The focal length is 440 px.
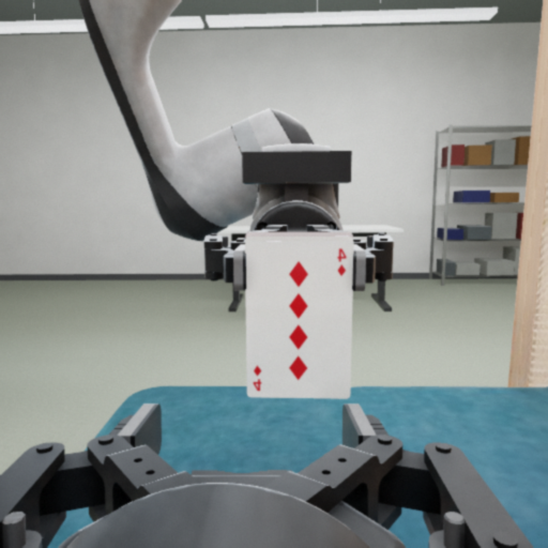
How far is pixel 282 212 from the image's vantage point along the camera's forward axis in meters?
0.350

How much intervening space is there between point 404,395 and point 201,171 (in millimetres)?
422

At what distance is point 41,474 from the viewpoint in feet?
0.433

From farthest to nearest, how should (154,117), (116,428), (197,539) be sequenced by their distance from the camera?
(154,117)
(116,428)
(197,539)

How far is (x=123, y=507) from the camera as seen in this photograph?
0.255ft

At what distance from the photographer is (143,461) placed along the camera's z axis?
129 millimetres

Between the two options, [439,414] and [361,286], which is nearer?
[361,286]

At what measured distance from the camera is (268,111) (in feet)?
1.498

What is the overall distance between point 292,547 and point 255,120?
43.5 cm

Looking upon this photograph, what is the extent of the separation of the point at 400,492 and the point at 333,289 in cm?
11.0

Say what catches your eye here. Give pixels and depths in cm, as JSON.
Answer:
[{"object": "playing card", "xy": [295, 306], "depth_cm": 23.8}]

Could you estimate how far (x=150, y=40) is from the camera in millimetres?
384

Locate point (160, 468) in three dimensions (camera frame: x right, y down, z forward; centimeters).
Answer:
(-3.2, 5.5, 12.6)

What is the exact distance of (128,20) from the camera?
1.184 feet

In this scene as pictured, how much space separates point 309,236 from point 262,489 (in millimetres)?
170

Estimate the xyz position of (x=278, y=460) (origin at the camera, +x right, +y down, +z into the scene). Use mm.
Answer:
(5, 200, 477)

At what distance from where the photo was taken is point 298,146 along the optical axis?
392mm

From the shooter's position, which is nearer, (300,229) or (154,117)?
(300,229)
